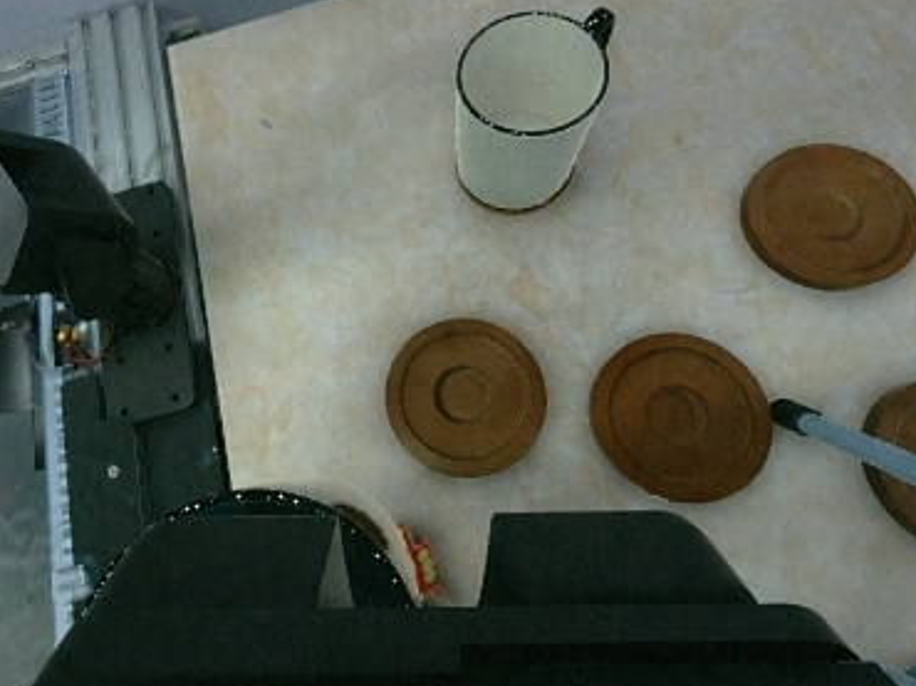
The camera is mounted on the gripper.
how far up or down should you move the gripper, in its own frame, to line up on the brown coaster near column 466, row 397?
down by 4.1 cm
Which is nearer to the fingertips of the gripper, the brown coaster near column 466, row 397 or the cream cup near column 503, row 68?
the brown coaster
